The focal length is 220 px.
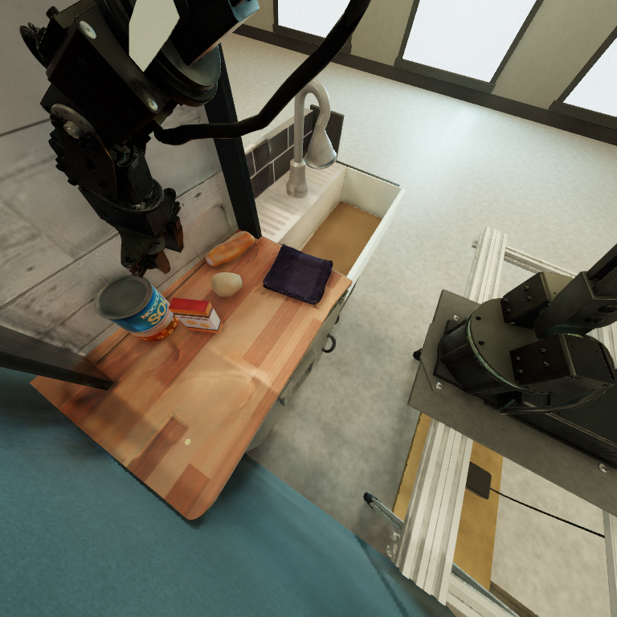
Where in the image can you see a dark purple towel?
(304, 272)

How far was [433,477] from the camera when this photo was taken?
0.24 m

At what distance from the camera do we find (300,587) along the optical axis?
0.26 m

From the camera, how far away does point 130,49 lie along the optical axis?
0.08 metres

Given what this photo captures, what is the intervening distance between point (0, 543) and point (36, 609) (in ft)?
0.15

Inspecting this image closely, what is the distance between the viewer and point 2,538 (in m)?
0.13

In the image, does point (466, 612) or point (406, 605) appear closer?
point (466, 612)

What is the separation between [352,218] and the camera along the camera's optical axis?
644mm

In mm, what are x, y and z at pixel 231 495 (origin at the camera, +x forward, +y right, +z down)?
(375, -130, 317)

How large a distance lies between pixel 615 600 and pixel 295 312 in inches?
17.50

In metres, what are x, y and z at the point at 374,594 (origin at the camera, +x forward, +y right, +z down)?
(0.365, 0.110, 0.474)

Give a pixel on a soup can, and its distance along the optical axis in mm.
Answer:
[132,306], 272 mm

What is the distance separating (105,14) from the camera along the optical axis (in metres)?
0.08

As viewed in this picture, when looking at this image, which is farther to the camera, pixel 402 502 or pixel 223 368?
pixel 402 502

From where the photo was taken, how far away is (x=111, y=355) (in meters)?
0.32

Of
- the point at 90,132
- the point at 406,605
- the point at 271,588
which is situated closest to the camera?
the point at 90,132

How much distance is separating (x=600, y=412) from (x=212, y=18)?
41.3 cm

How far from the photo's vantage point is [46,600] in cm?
11.8

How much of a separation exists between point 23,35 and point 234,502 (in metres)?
0.51
